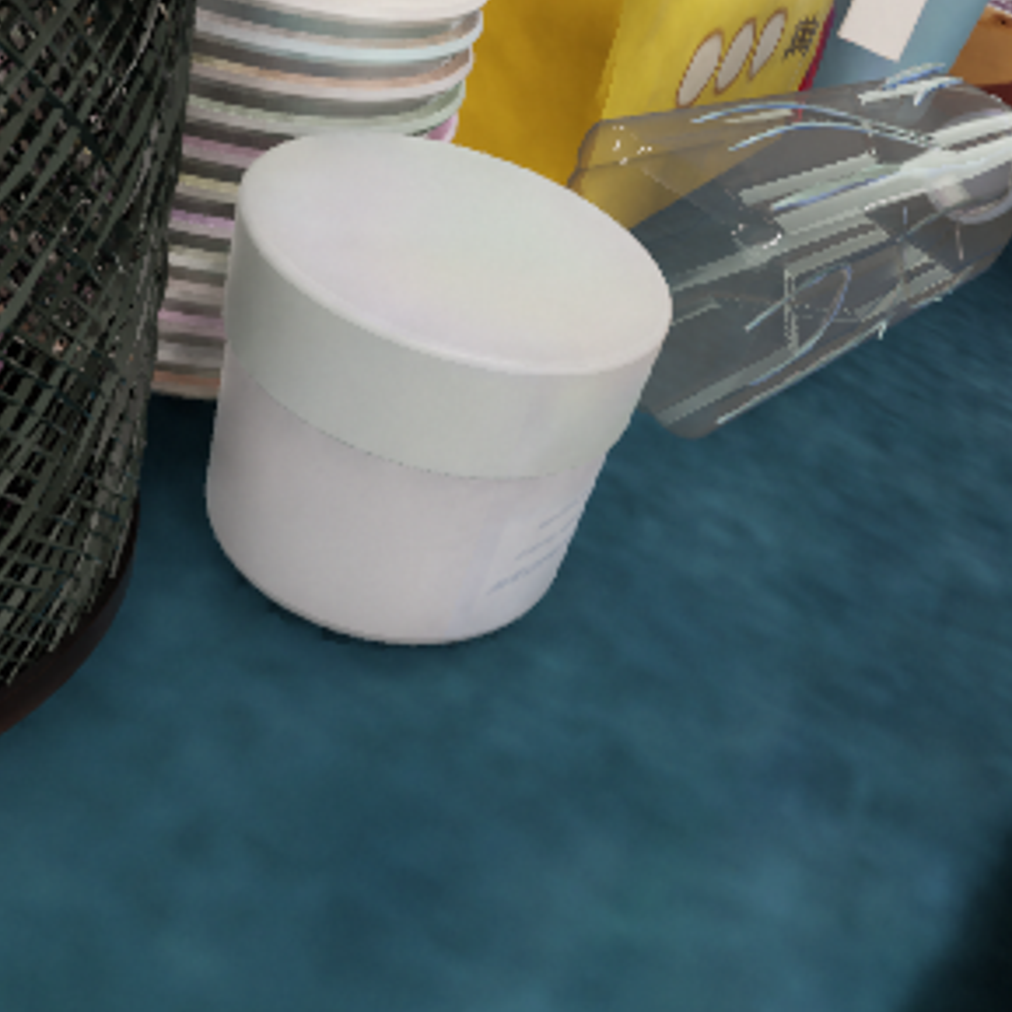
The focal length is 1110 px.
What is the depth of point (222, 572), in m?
0.144
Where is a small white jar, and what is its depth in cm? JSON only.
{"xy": [456, 579], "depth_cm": 13.6}
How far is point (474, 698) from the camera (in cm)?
14.2
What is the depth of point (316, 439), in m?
0.123
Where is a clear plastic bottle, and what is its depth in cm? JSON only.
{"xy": [824, 194], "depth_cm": 19.1}
